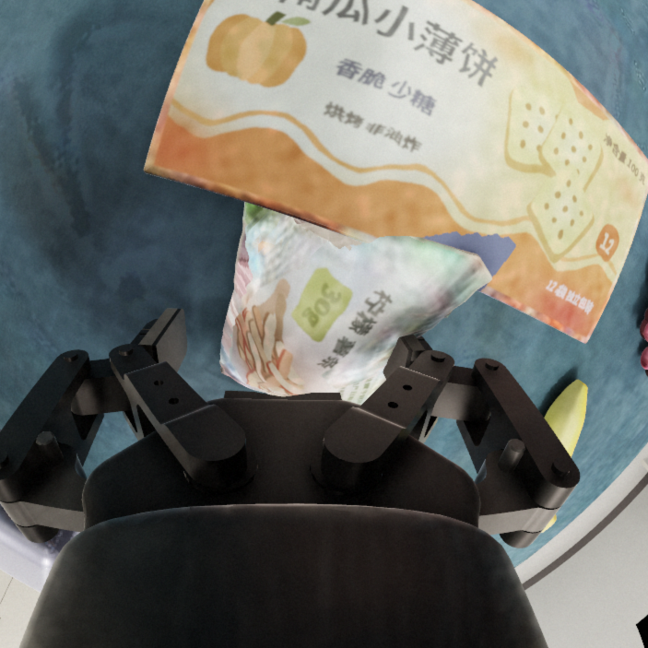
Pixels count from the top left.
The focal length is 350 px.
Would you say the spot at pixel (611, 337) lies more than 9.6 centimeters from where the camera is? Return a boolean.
True
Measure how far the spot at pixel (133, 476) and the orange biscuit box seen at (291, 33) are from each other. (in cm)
12.0 centimeters.
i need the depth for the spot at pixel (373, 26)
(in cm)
7.7 centimeters.
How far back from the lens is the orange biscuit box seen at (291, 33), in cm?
7.6 centimeters.
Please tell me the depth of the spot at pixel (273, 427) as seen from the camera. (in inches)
3.0 inches.
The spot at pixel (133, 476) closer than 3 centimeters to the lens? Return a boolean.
False
